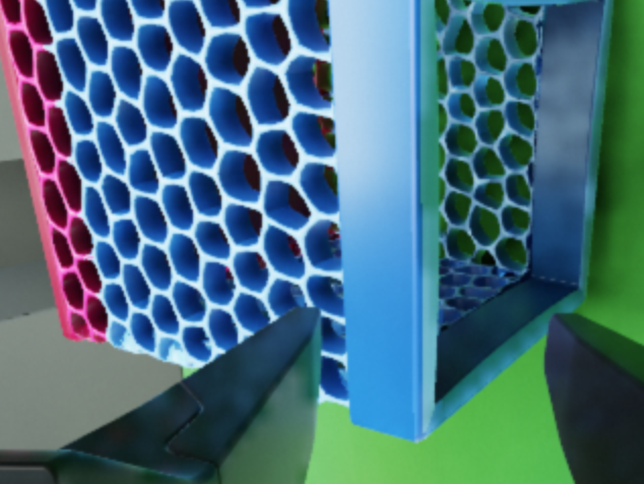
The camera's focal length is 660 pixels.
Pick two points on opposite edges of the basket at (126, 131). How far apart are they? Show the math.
True span ≈ 17.3 cm
Edge pixels: (20, 141), (593, 213)
Apparent span = √((593 − 20)² + (213 − 141)²) = 578 px
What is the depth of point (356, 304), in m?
0.137
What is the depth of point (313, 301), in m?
0.148
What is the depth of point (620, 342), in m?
0.091
